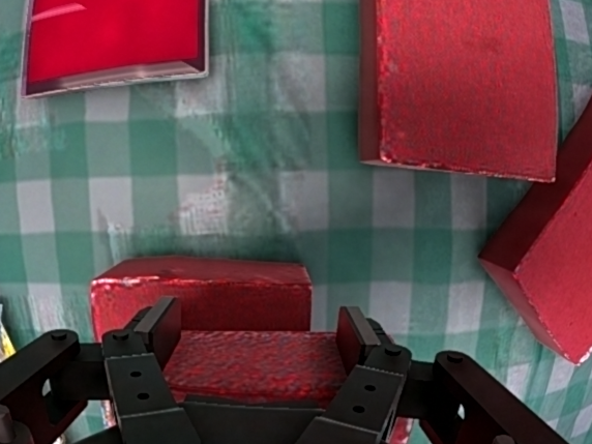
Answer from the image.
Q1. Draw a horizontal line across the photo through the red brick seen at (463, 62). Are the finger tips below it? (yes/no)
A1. Yes

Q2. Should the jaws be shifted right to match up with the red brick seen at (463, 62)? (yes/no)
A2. Yes

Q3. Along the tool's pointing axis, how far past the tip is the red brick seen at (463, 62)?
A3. 4.0 centimeters

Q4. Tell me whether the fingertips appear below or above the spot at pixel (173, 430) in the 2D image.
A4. Above

